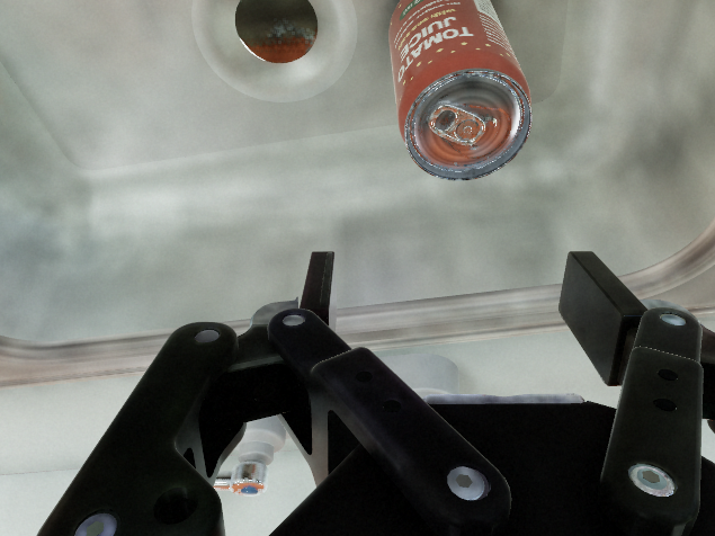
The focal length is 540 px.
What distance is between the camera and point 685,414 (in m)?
0.09

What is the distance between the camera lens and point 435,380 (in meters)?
0.32

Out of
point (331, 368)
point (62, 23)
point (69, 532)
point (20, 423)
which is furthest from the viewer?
point (20, 423)

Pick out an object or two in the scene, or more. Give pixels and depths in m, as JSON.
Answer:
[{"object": "faucet handle", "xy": [252, 481], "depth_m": 0.305}, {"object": "red can", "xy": [474, 78], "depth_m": 0.214}]

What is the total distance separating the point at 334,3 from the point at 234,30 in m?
0.06

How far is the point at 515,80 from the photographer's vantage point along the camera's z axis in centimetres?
21.7

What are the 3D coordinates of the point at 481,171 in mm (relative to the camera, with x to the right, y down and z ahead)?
(57, -44, 246)

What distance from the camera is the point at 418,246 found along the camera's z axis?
329mm

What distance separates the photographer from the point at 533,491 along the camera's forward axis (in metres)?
0.08

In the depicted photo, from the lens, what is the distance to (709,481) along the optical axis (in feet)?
0.27

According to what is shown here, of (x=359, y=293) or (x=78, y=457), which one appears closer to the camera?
(x=359, y=293)

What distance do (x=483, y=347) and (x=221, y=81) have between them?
8.77 inches

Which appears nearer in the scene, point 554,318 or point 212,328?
point 212,328

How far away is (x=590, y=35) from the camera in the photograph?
0.30 m

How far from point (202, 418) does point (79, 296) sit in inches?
10.84

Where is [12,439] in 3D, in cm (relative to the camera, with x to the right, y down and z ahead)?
(-25.8, 12.9, 40.4)

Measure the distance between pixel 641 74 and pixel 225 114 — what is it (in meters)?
0.24

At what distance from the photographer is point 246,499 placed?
0.40 metres
